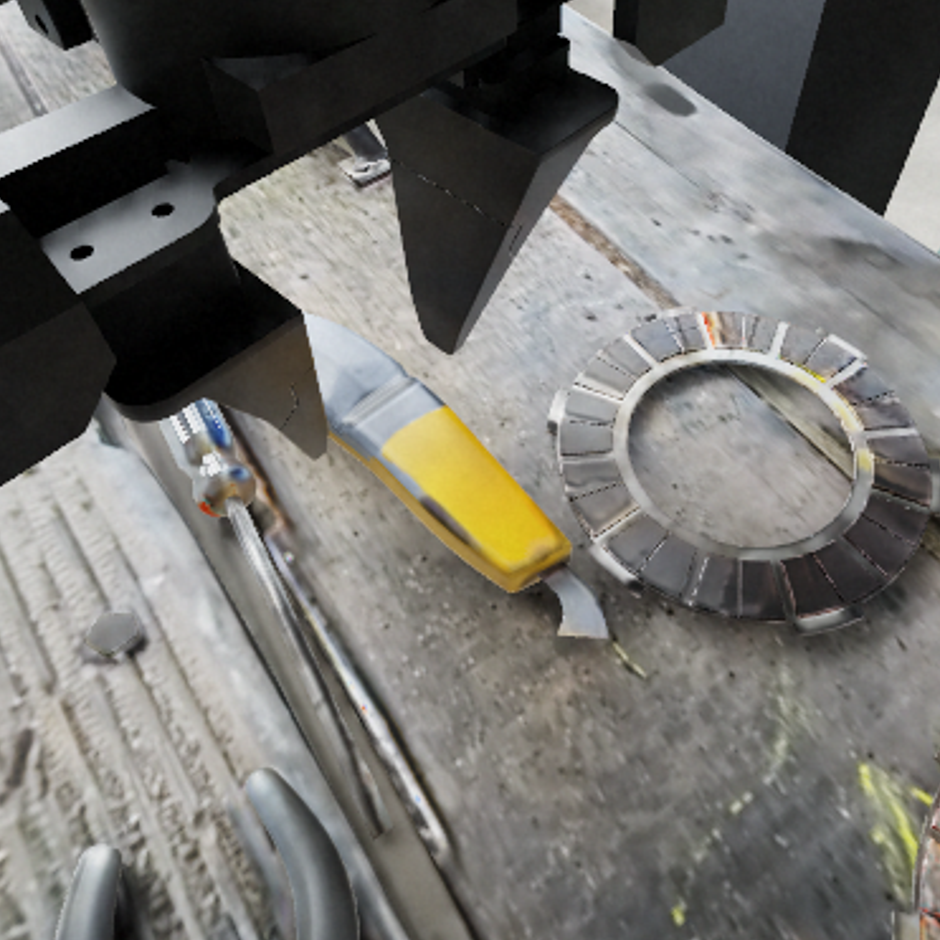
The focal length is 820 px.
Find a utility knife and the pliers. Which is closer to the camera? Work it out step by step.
Utility knife: pixel (406, 447), depth: about 20.1 cm
Pliers: pixel (312, 905), depth: about 14.1 cm
Depths: 14.1 < 20.1
Closer: pliers
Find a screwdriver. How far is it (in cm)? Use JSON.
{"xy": [219, 492], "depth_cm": 19.6}
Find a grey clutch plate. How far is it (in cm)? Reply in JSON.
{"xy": [850, 571], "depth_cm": 19.2}
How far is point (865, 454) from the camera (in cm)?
21.4
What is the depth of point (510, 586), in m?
0.186
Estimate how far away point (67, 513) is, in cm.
19.7
